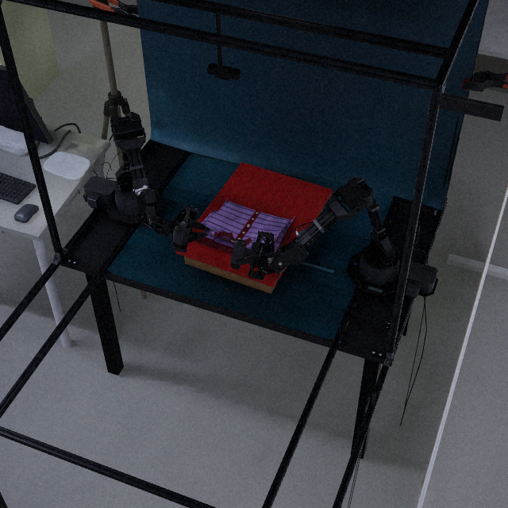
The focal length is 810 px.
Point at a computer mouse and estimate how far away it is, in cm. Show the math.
Position in the image: (27, 213)
Edges: (17, 221), (34, 204)
Apparent span = √((34 - 17)² + (221 - 204)²) = 24 px
True span ≈ 9.1 cm
Depth = focal length · true span / apparent span = 810 · 9.1 / 24 = 307.1 cm
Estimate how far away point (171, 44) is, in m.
2.939
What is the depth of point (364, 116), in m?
2.841
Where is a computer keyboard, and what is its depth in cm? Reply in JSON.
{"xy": [8, 190], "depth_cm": 310.3}
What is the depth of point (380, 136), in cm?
287.3
